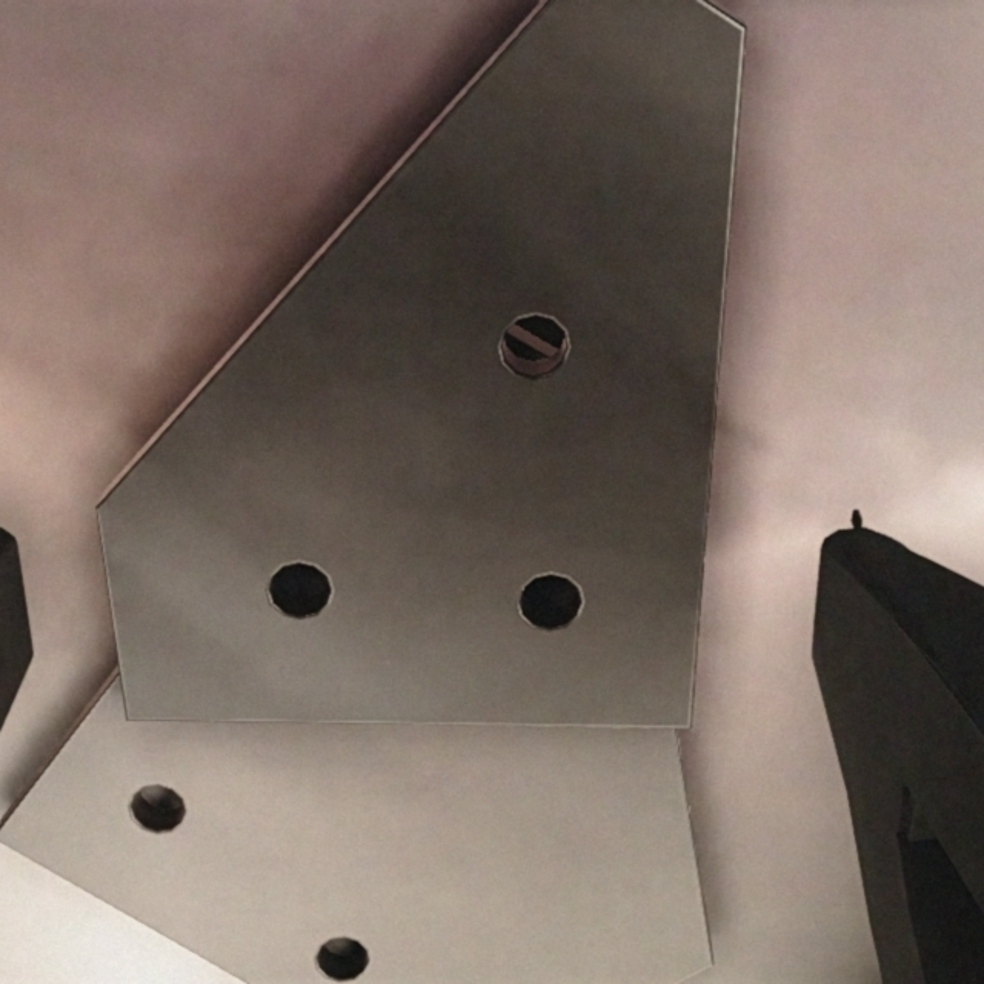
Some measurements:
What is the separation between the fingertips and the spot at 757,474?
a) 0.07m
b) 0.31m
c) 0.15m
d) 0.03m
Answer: d
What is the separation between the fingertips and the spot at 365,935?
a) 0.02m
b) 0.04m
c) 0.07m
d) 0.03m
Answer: b
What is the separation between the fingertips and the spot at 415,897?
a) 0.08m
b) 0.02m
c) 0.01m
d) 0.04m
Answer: d
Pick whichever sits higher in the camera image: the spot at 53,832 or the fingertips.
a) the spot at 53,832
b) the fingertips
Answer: b
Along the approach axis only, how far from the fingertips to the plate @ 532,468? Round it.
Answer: 0.01m
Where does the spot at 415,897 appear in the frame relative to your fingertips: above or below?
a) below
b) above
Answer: a
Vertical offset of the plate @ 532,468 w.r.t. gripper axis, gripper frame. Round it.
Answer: 0.01m up
